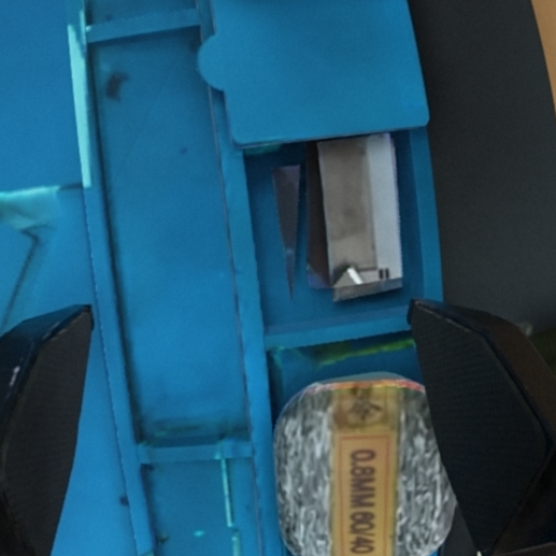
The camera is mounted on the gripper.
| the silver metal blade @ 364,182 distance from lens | 13.3 centimetres |
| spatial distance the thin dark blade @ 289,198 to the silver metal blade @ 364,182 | 1.9 centimetres |
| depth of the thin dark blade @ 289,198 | 13.4 centimetres |
